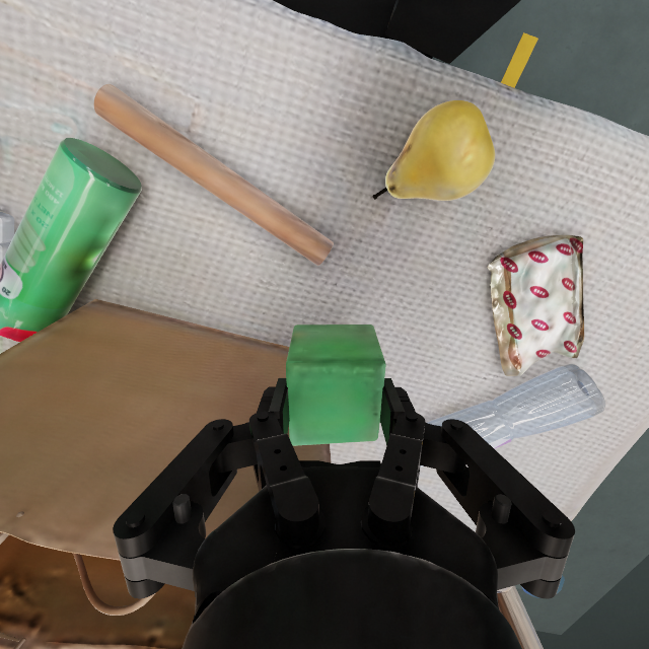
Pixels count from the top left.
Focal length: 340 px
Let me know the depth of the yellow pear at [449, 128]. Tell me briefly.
About 26.5 centimetres.

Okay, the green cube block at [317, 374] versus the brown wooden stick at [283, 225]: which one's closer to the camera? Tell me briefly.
Should be the green cube block.

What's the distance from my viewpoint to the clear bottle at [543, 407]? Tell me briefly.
Close to 39.3 centimetres.

